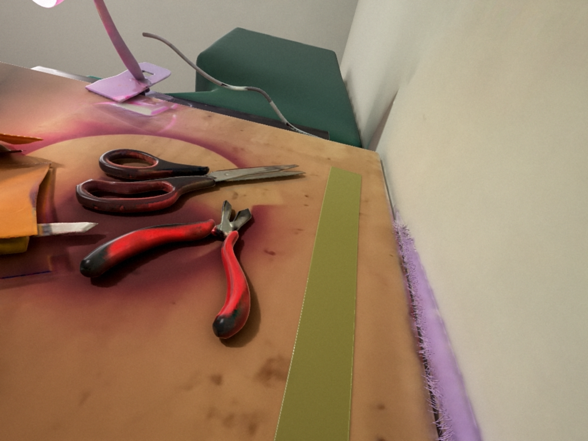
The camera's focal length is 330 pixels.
**Question:** Compute the depth of the red handled pliers @ x=238, y=314 in camera coordinates. A rough figure will do.
**Answer:** approx. 0.18 m

**Question:** Tell me how far into the scene the spot at pixel x=392, y=281 sits, measured from the camera. A rough figure will do.
**Answer:** approx. 0.25 m

**Question:** does the camera sit more than 0.3 m from the craft knife @ x=76, y=227
Yes or no?
**Answer:** no

**Question:** Camera-to-yellow green ruler @ x=321, y=340 range? A rough figure will do.
**Answer:** approx. 0.20 m

